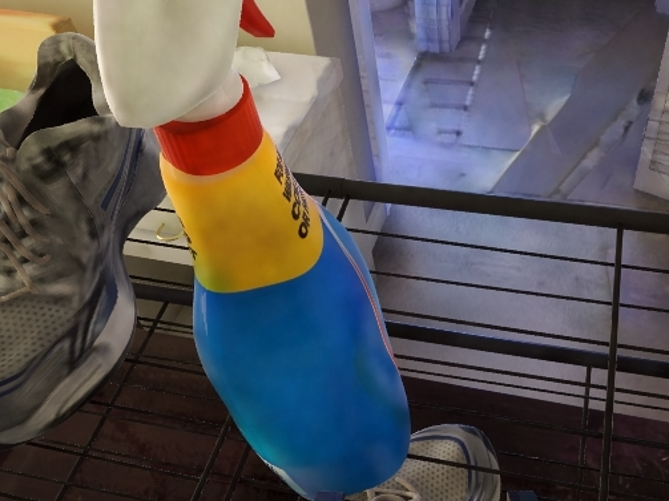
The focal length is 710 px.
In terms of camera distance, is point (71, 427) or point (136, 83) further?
point (71, 427)

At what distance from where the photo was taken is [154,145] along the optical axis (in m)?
0.518

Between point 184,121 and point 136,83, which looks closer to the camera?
point 136,83

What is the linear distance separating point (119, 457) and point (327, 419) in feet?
1.749

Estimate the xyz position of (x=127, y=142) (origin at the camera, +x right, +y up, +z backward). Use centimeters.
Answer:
(-12.7, 6.7, -46.4)

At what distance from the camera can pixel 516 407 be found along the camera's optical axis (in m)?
0.718

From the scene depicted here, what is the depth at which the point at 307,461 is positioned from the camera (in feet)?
1.031

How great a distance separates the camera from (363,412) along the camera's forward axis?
30.3 centimetres

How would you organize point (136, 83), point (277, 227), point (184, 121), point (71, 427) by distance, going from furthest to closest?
point (71, 427) > point (277, 227) > point (184, 121) > point (136, 83)

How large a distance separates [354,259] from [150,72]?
5.09 inches

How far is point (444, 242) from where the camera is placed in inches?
18.33

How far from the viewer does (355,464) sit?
0.329 m

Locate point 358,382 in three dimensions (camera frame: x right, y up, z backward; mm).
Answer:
(11, -54, -293)

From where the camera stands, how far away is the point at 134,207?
19.43 inches

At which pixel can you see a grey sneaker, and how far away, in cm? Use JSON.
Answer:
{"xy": [40, 328], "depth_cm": 40.7}

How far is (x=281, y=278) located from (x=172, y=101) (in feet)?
0.300

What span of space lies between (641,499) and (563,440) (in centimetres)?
36.4

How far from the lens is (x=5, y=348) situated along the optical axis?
1.327ft
